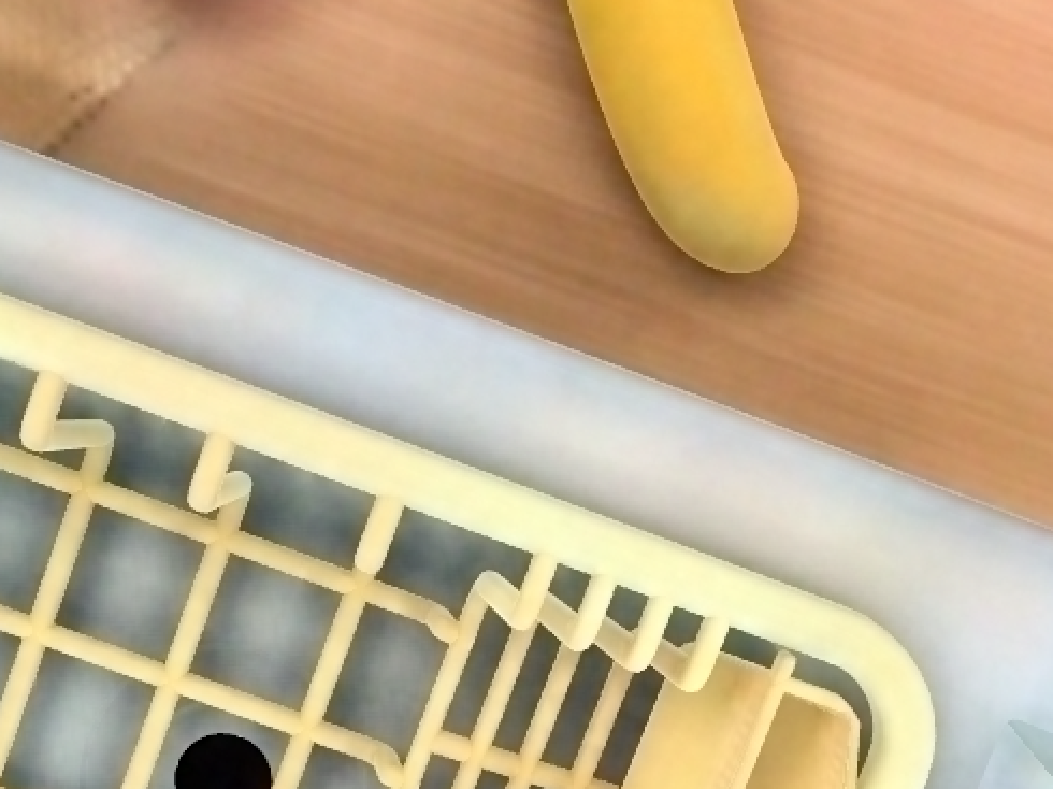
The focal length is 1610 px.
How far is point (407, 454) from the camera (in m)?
0.217
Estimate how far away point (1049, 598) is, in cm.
22.8
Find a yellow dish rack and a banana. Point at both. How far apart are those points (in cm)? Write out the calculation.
Yellow dish rack: at (759, 762), depth ~ 25.3 cm
Banana: at (693, 138), depth ~ 27.2 cm
Difference across the image ~ 10.4 cm
Depth difference = 27.2 - 25.3 = 1.9 cm
Distance = sqrt(difference across the image**2 + depth difference**2) = sqrt(10.4**2 + 1.9**2) = 10.6 cm
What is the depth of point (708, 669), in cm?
22.1
